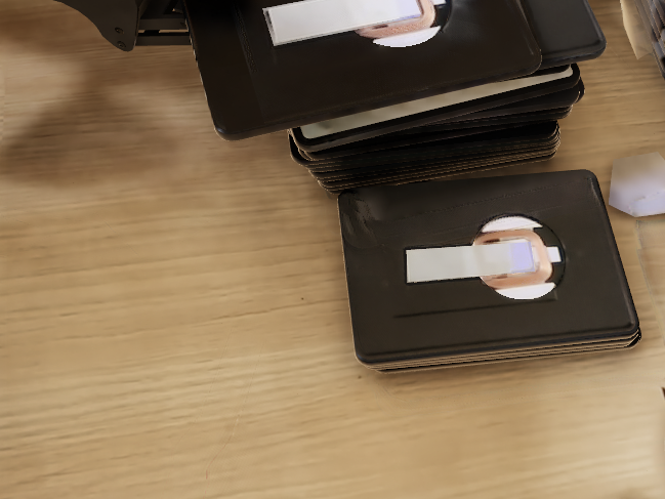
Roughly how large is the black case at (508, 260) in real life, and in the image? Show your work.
Physical span ≈ 15.1 cm
Edge pixels: (346, 279), (617, 249)
Span in pixels = √((617 - 346)² + (279 - 249)²) = 273 px
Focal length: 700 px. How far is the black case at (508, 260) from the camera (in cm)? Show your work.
Depth = focal length · physical span / span in pixels = 700 · 15.1 / 273 = 38.7 cm
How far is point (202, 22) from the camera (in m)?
0.314
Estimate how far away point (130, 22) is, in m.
0.342
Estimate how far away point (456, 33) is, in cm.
32.1
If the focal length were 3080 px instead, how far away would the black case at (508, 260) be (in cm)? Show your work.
Depth = focal length · physical span / span in pixels = 3080 · 15.1 / 273 = 170.4 cm
